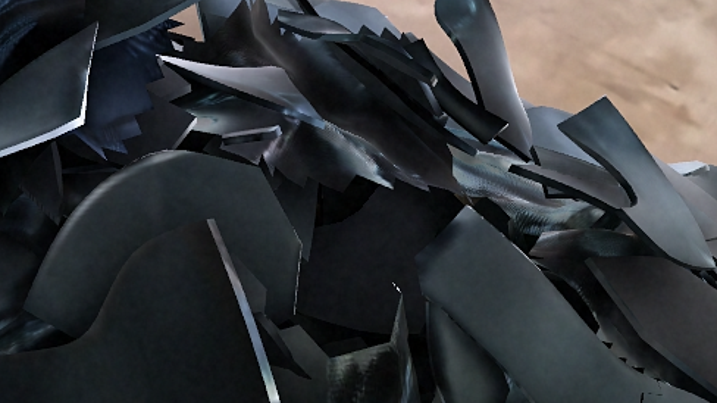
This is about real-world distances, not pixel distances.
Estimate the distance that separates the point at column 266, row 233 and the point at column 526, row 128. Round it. 10cm.
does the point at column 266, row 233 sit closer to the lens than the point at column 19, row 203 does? Yes.
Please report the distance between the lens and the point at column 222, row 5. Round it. 28cm.
